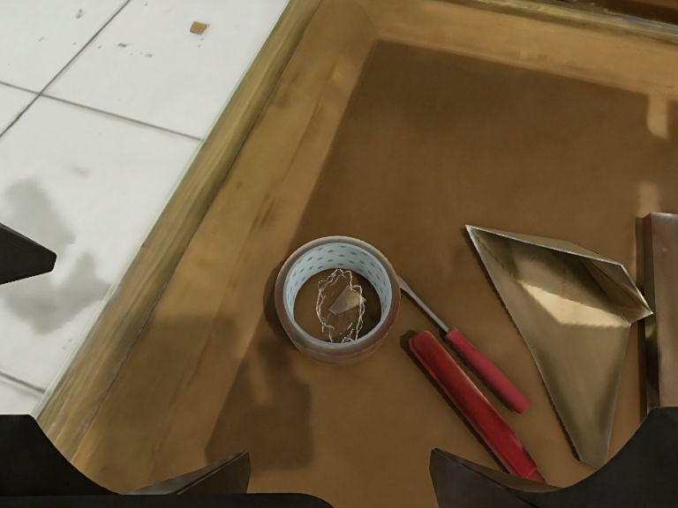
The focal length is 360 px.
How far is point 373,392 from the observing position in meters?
0.306

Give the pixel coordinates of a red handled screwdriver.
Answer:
(483,369)

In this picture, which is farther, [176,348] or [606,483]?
[176,348]

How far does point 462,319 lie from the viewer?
1.089 feet

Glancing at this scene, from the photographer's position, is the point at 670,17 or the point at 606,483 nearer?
the point at 606,483

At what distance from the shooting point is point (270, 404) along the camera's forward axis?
302 millimetres

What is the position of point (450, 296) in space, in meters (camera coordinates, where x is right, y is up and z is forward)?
(0.105, -0.041, 0.341)

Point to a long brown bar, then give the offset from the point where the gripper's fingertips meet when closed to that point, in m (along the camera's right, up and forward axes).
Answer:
(659, 282), offset (0.293, 0.055, 0.188)

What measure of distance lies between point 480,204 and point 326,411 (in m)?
0.258

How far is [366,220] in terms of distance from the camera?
14.75 inches

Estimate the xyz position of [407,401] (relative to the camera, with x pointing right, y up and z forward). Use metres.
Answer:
(0.057, -0.124, 0.303)

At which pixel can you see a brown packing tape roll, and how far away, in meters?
(318, 258), 0.322 meters

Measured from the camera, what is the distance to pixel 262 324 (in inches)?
12.96

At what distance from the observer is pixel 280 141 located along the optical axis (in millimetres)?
409

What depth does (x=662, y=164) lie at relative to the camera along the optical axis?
40.7 cm

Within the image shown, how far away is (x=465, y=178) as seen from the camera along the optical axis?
0.397 m

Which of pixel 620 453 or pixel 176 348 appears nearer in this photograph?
pixel 620 453

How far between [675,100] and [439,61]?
0.294 metres

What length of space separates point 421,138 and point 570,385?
28.9 cm

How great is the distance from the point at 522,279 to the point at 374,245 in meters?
0.143
